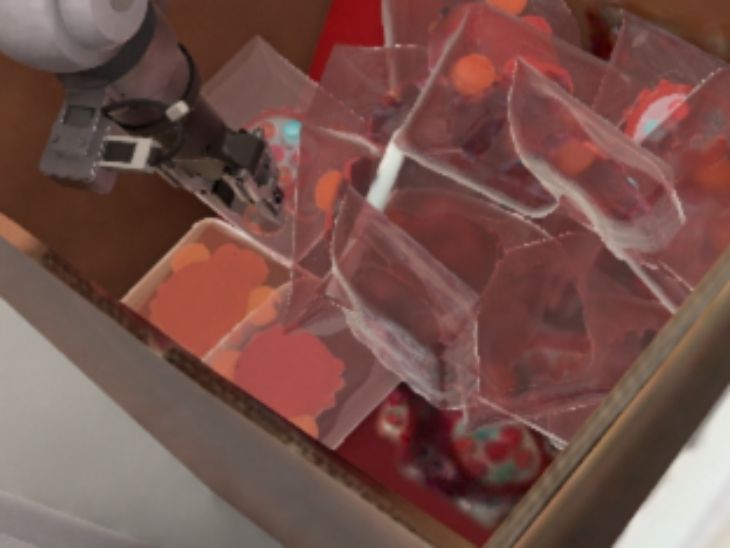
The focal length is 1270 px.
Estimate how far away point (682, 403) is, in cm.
49.1
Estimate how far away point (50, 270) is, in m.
0.548
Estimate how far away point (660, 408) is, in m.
0.474
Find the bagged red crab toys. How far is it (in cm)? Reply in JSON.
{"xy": [448, 289], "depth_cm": 86.0}
